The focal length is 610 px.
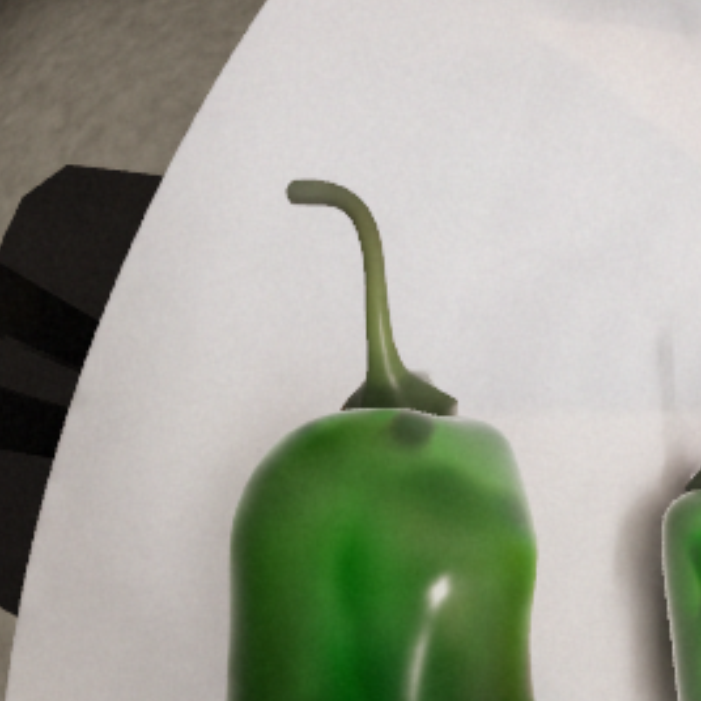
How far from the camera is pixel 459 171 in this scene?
17.2 cm

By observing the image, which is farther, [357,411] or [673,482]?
[673,482]

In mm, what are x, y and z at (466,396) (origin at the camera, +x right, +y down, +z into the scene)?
(30, 12, 153)

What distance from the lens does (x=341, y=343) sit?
0.163 meters

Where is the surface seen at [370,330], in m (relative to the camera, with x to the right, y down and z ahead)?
(0.002, -0.003, 0.079)

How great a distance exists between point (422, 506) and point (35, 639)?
0.158m

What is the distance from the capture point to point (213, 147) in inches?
7.43

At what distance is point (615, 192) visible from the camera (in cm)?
16.3

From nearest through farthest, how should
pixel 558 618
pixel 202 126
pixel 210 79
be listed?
pixel 558 618 < pixel 202 126 < pixel 210 79

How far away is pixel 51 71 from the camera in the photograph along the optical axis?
4.154ft

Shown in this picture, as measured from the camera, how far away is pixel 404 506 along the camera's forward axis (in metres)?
0.060

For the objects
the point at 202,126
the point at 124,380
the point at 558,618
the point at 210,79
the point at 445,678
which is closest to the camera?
the point at 445,678

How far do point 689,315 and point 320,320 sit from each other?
0.333 feet

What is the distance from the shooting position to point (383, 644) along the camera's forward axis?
54 millimetres

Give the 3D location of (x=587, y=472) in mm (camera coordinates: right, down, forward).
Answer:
(60, 30, 143)

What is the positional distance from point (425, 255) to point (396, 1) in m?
0.105

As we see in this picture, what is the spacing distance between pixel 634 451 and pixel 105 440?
146 millimetres

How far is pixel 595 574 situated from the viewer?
136 mm

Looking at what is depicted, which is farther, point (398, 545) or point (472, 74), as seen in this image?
point (472, 74)

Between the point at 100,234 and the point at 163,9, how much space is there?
2.652ft

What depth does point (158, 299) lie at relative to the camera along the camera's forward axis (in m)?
0.176
